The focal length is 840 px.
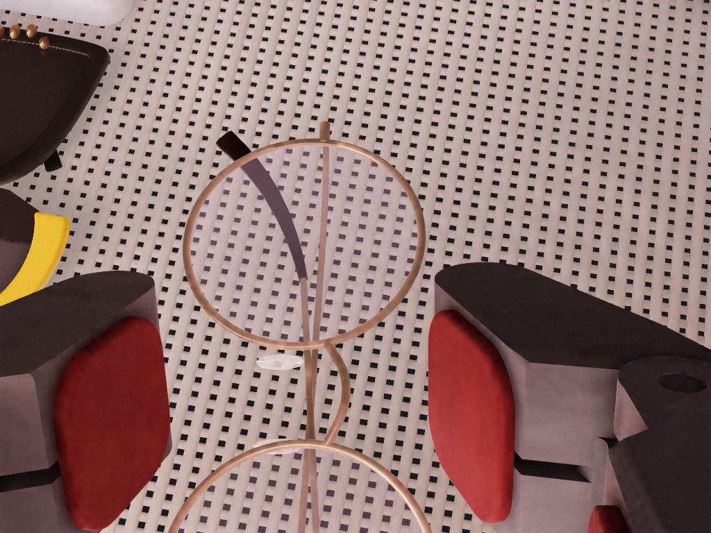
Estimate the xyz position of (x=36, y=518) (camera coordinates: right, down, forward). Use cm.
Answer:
(-4.8, 3.8, 12.7)

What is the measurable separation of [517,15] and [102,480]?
0.198 meters

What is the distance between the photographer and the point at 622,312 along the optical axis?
0.445ft

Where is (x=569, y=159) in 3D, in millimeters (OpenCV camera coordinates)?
(64, -32, 253)

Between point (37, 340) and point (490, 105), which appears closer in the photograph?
point (37, 340)

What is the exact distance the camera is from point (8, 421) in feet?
0.399

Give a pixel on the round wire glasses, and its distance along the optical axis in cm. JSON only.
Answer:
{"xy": [309, 242], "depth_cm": 17.2}

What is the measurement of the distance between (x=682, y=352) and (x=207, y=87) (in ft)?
0.591

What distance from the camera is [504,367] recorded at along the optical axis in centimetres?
12.6

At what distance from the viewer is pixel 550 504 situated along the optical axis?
0.412ft

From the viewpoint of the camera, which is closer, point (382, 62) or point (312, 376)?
point (312, 376)

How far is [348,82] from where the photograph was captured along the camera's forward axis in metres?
0.261

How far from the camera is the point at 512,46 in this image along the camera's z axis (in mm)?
265

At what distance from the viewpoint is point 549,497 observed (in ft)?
0.411

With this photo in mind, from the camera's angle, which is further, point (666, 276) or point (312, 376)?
point (666, 276)

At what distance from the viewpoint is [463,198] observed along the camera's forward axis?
24.9cm

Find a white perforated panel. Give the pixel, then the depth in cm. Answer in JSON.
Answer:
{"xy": [438, 48], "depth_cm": 26.4}

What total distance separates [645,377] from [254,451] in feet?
0.246

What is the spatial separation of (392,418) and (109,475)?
10.4 centimetres
